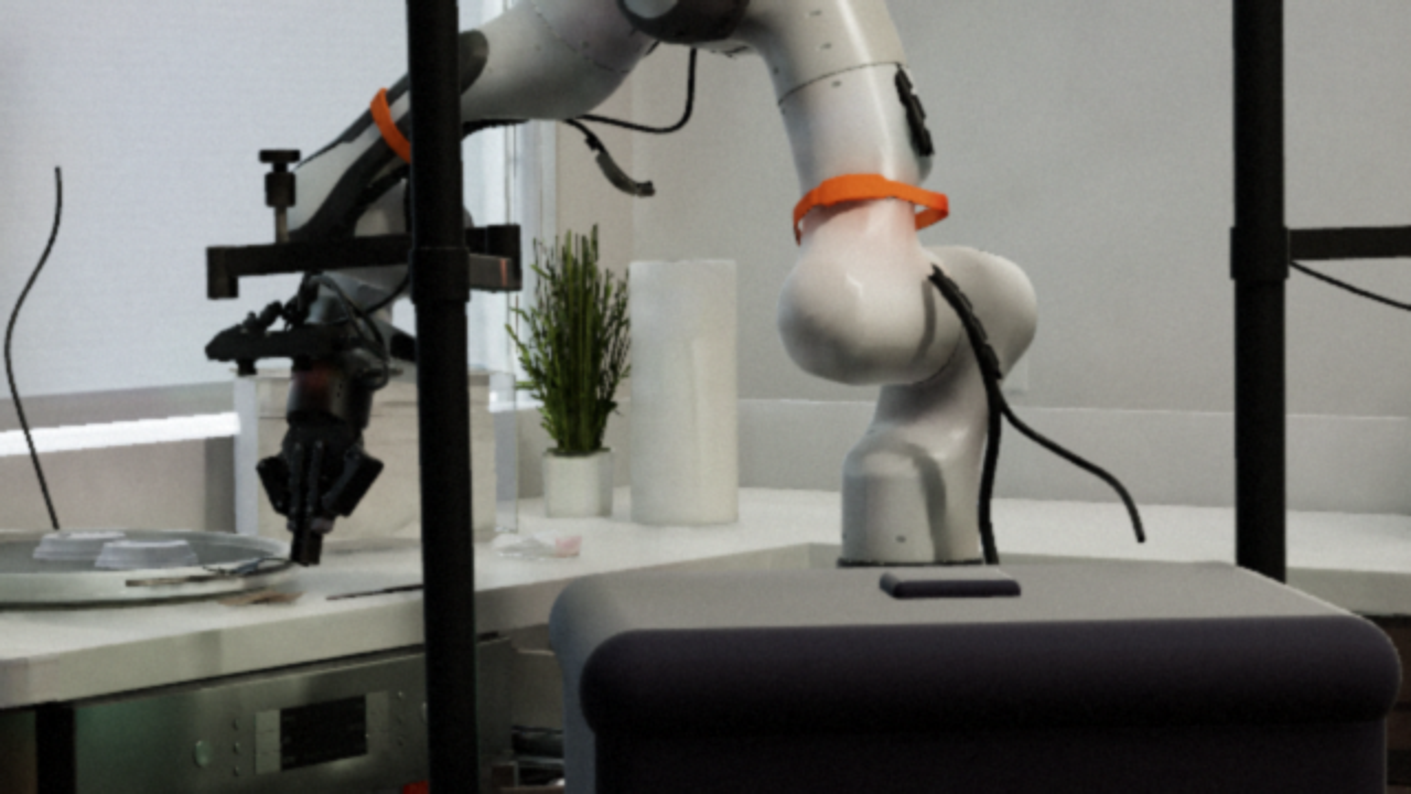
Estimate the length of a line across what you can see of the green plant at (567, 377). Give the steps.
Actual size ≈ 31.1 cm
Edges: (567, 229), (567, 518)
Apparent size = 518 − 229 = 289 px
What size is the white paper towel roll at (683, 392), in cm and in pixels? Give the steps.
Actual size ≈ 27.9 cm
Edges: (682, 260), (685, 526)
Apparent size = √((685 − 682)² + (526 − 260)²) = 266 px
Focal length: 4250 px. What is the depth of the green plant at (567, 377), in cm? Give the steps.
Depth = focal length × actual size ÷ apparent size = 4250 × 31.1 ÷ 289 = 457.4 cm
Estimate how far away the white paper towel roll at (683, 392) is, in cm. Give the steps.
Depth = focal length × actual size ÷ apparent size = 4250 × 27.9 ÷ 266 = 445.8 cm
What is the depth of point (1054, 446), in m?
3.287
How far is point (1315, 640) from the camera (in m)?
2.784
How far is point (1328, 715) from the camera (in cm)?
278.4
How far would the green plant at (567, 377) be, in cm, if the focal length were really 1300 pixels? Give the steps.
Depth = focal length × actual size ÷ apparent size = 1300 × 31.1 ÷ 289 = 139.9 cm
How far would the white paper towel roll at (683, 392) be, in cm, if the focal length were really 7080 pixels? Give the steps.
Depth = focal length × actual size ÷ apparent size = 7080 × 27.9 ÷ 266 = 742.6 cm
